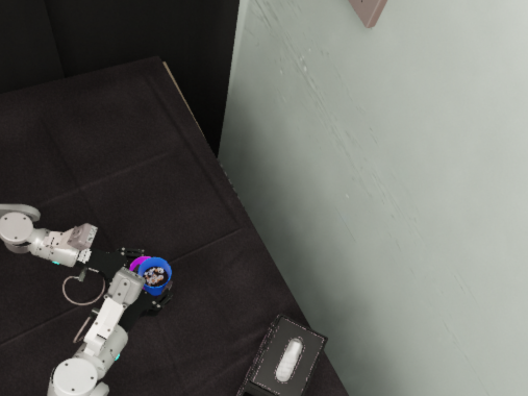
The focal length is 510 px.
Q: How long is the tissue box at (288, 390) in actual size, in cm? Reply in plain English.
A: Taking its longest dimension, the tissue box at (288, 390) measures about 16.4 centimeters.
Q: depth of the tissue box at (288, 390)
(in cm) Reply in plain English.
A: The tissue box at (288, 390) sits 112.1 centimeters from the camera.
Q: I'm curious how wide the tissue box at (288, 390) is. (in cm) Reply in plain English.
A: Measured across, the tissue box at (288, 390) comes to 11.4 centimeters.
